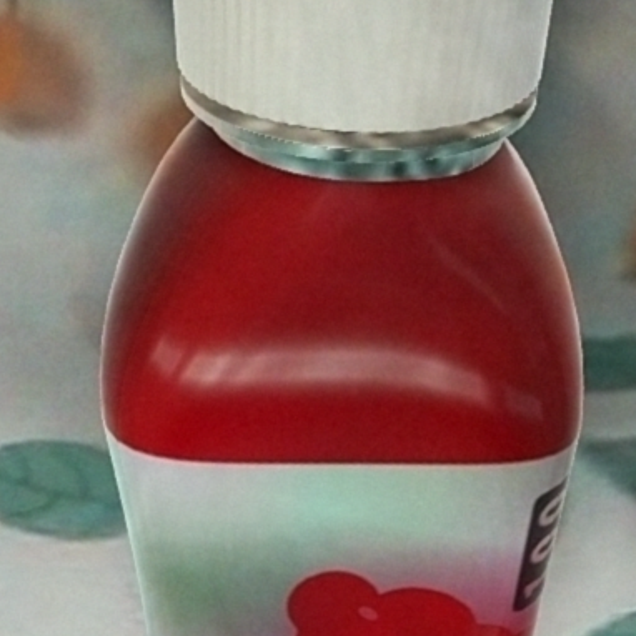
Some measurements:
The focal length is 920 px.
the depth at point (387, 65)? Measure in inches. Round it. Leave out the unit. 3
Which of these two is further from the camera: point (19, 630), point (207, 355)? point (19, 630)
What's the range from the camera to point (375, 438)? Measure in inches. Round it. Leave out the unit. 4
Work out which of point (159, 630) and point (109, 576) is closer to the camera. point (159, 630)
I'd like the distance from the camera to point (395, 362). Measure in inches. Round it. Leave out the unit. 4
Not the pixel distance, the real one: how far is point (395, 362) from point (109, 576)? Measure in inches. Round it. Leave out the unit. 5
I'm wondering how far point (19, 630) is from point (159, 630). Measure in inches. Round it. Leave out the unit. 4
